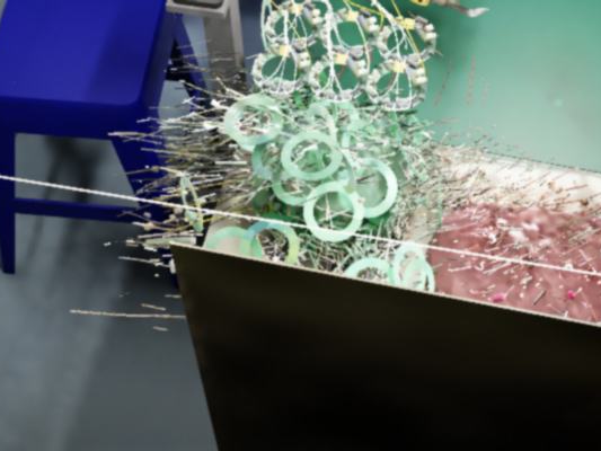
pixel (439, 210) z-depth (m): 1.68
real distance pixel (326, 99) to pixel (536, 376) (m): 0.39
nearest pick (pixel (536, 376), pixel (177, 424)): pixel (536, 376)
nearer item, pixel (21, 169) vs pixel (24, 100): pixel (24, 100)
